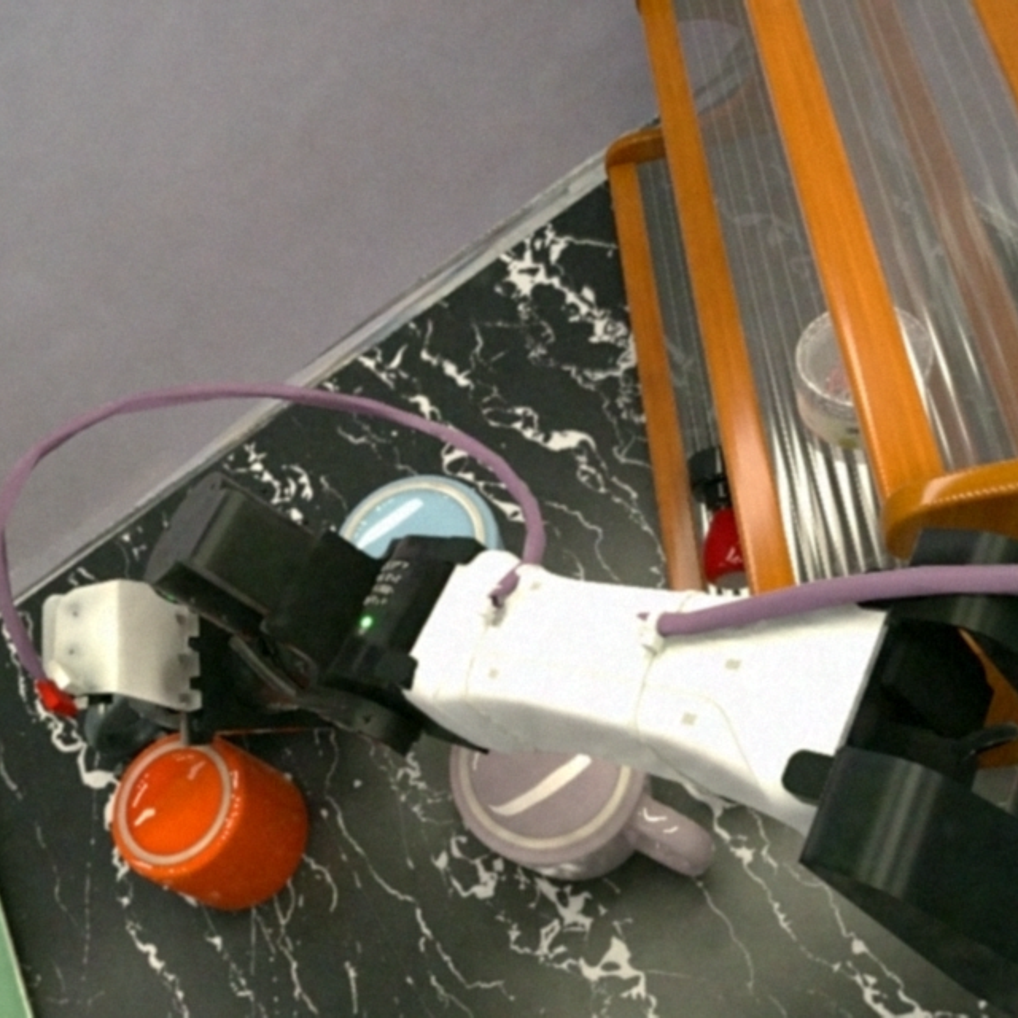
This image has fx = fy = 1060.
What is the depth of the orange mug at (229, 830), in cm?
63.1
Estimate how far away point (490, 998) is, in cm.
58.0
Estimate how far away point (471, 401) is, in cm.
78.0
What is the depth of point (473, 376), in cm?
79.1
